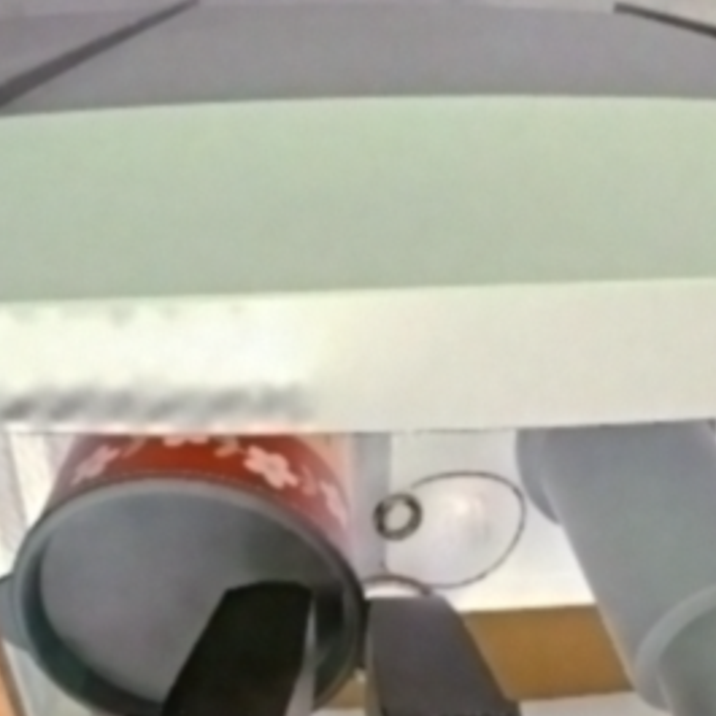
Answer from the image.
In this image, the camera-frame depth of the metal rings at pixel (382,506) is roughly 208 millimeters.
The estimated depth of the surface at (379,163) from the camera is 128 millimeters.
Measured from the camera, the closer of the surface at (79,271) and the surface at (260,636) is the surface at (79,271).
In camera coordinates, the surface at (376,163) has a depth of 128 millimeters.
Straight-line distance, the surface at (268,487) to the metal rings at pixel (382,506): 75 millimeters.
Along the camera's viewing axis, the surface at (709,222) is 101 millimeters out.
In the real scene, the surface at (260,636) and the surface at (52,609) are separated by 45 millimeters, point to point.
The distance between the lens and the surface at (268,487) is 137 millimeters.
